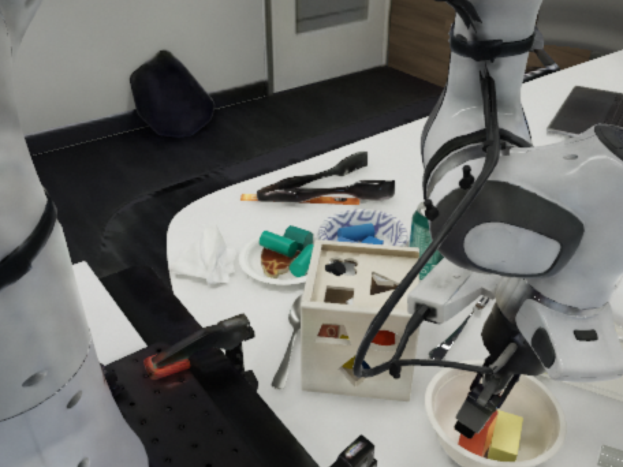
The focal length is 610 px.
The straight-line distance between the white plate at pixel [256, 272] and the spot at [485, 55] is 577mm.
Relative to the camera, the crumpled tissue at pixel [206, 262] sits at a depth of 979mm.
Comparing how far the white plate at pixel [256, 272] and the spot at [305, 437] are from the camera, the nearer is the spot at [305, 437].
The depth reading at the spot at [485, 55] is 486mm.
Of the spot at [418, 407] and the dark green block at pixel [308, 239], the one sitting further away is the dark green block at pixel [308, 239].
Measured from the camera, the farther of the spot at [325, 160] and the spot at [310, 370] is the spot at [325, 160].
